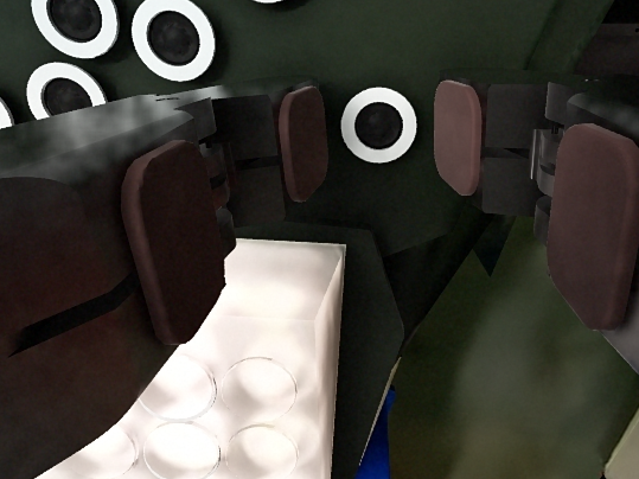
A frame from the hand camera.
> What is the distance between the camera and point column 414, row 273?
7.7 in
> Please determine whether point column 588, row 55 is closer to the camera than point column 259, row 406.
nope
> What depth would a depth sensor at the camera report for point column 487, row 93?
3.8 in
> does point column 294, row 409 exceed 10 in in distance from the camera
nope
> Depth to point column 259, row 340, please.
6.2 in
